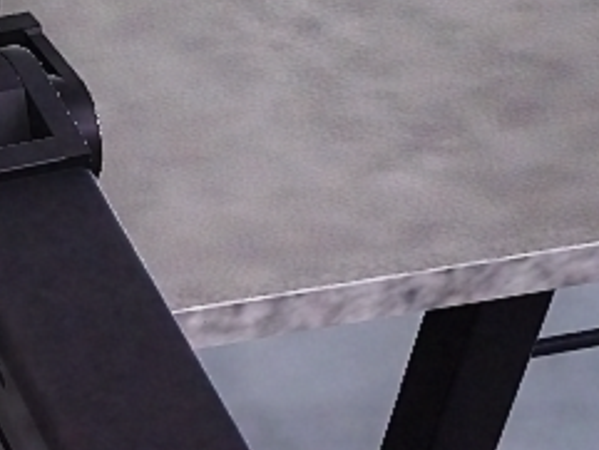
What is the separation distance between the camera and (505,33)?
1147 millimetres

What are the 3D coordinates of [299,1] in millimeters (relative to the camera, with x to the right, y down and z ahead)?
(0, -98, 1137)

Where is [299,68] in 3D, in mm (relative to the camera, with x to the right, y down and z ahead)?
(0, -67, 1106)

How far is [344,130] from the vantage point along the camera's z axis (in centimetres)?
108.4

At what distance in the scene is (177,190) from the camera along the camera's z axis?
1.041 metres

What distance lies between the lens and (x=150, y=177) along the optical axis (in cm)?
104.4

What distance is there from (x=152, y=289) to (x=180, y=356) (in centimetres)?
2.6

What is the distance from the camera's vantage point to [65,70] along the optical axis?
784mm

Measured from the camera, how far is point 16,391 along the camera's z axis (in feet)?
2.259

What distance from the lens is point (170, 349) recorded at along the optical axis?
0.700 metres

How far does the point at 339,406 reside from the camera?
198.4 cm

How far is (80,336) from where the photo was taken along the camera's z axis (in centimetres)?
69.7

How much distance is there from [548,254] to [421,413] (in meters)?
0.228

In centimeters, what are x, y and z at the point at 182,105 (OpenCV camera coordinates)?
(-4.8, -5.0, 107.7)
